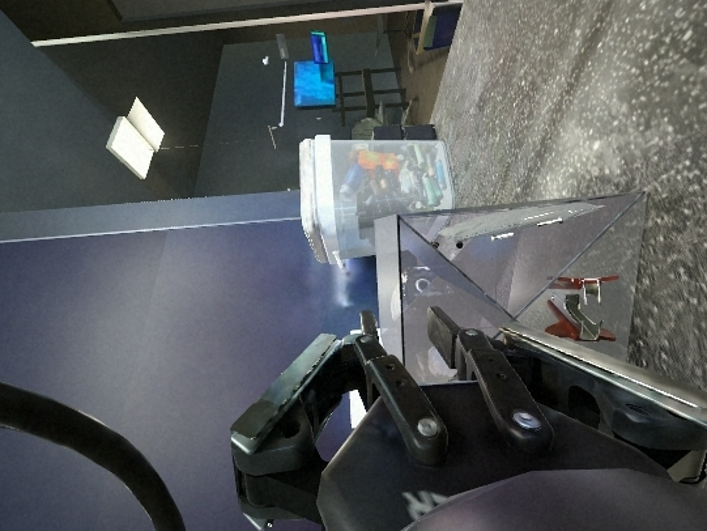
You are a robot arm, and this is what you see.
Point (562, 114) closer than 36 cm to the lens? yes
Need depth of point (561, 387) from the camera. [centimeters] About 10.0 cm.
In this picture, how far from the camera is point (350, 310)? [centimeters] Roughly 64.5 cm.
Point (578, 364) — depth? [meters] 0.094 m.
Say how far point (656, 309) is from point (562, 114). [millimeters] It comes to 162 mm.
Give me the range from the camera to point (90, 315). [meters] Roughly 0.645 m from the viewpoint.
